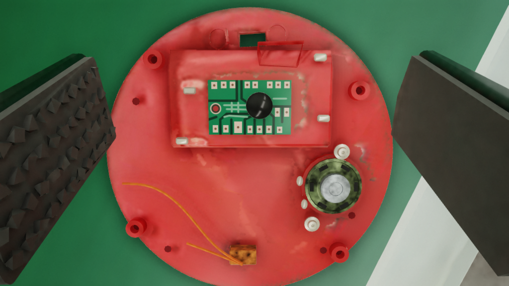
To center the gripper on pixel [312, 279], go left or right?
Right.
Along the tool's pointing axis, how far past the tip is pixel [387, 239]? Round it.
0.02 meters.
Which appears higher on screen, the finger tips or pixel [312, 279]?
The finger tips.
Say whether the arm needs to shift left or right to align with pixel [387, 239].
Right.
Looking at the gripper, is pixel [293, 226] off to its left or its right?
Right.
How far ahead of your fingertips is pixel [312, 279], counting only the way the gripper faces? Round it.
0.01 meters.
